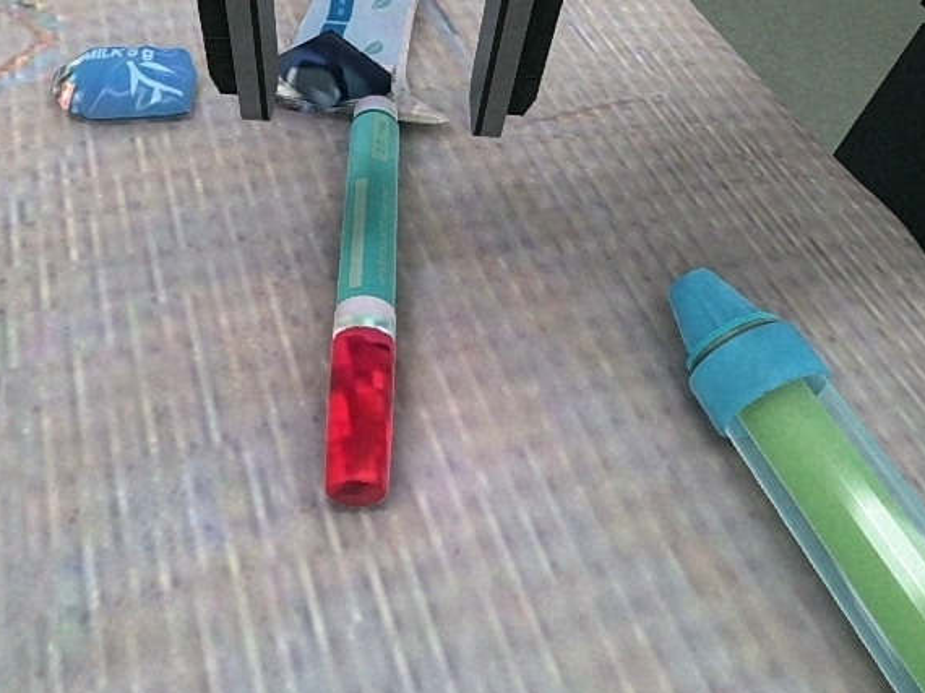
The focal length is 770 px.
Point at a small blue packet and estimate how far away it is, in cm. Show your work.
Pixel: (135, 86)
Edge pixels: (50, 86), (195, 79)
Size in pixels = sqrt((195 - 50)**2 + (86 - 79)**2) = 145 px
True size ~ 5.1 cm
Distance = focal length * true size / size in pixels = 770 * 5.1 / 145 = 27.1 cm
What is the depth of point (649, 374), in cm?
22.6
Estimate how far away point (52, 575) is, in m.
0.18
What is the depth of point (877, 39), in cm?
166.8
